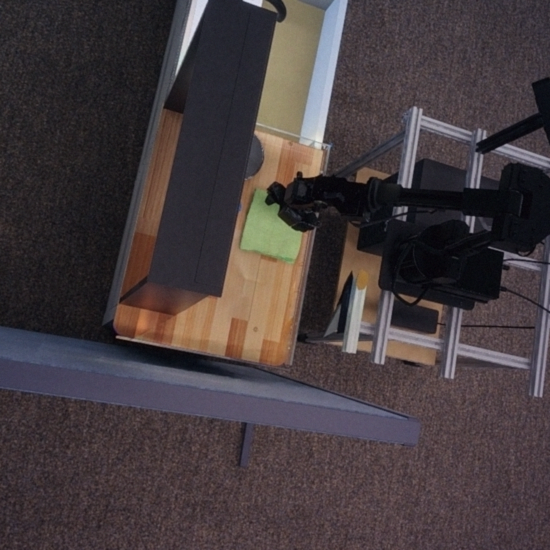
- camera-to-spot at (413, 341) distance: 1.19m
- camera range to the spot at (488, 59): 1.94m
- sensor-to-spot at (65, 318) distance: 1.48m
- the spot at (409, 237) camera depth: 1.15m
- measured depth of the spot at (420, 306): 1.54m
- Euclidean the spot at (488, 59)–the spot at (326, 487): 1.32m
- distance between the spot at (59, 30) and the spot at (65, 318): 0.69m
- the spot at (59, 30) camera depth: 1.55m
